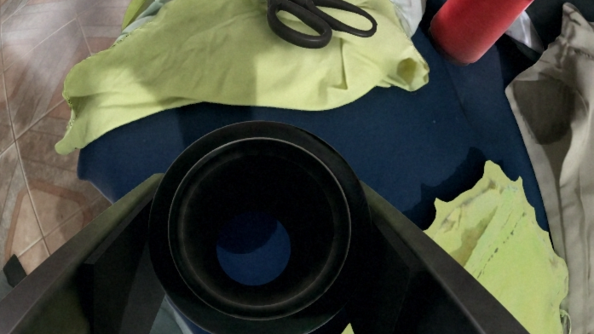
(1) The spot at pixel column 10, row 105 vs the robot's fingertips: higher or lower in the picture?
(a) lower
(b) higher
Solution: (b) higher
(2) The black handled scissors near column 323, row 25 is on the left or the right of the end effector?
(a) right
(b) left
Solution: (a) right
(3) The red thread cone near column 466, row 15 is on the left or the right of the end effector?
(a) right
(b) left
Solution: (a) right
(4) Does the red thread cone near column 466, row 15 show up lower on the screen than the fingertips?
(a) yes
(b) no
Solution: (b) no
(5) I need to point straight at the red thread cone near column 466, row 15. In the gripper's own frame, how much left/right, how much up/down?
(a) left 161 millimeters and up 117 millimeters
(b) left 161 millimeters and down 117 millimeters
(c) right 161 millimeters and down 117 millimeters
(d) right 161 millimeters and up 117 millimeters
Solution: (d) right 161 millimeters and up 117 millimeters
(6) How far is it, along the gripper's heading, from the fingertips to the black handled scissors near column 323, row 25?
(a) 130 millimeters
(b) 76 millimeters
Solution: (a) 130 millimeters
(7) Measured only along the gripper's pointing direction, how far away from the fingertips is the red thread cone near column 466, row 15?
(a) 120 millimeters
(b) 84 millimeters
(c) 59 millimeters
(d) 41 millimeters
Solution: (a) 120 millimeters
